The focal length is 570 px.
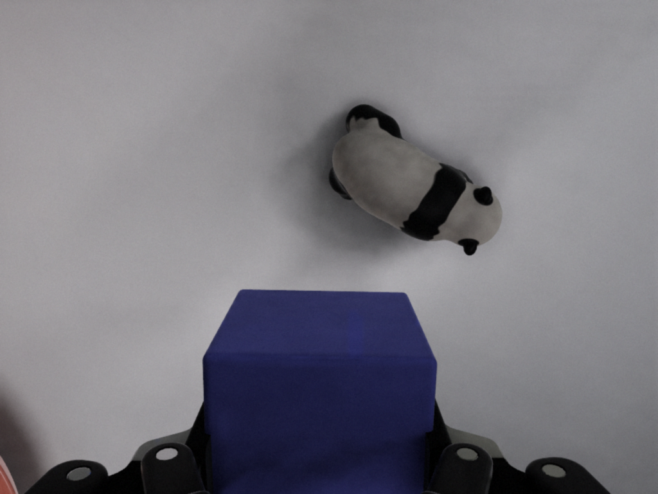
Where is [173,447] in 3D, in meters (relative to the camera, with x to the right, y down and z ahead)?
(-0.037, 0.048, 0.136)

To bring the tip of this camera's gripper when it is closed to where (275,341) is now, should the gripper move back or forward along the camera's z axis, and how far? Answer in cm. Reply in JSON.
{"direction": "back", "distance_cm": 3.1}

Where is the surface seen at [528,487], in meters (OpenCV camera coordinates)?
(0.045, 0.054, 0.127)

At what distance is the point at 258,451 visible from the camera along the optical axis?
0.487ft

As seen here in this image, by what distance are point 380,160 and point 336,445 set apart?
0.408 feet

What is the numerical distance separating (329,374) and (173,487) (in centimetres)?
4.4

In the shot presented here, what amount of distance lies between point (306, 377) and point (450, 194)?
121mm

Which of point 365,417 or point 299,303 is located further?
point 299,303

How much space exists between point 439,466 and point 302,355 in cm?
4.2

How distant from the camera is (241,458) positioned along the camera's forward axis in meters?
0.149

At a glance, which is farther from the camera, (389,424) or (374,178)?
(374,178)

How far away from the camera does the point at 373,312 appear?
177mm

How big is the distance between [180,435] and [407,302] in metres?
0.082

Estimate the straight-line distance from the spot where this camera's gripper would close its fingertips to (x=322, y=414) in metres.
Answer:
0.038

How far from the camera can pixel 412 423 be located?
5.77 inches

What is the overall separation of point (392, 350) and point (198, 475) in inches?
2.20

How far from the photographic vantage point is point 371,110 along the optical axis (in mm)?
252

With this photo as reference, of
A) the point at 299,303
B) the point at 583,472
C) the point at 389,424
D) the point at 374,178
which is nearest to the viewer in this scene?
the point at 583,472

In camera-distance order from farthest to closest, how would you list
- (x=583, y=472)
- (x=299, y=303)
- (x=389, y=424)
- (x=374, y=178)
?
(x=374, y=178) → (x=299, y=303) → (x=389, y=424) → (x=583, y=472)

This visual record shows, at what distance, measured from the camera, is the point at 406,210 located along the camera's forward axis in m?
0.239

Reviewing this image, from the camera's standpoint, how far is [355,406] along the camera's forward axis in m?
0.146

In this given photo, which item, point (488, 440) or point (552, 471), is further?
point (488, 440)

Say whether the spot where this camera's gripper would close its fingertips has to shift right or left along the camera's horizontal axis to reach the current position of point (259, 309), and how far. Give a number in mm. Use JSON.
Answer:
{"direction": "left", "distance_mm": 19}

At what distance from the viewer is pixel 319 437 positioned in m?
0.147

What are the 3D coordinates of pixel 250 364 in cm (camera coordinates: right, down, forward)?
(-2.0, 3.0, 14.3)

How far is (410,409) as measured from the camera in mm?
146

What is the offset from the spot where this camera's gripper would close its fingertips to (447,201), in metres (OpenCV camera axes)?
(0.052, -0.070, 0.052)
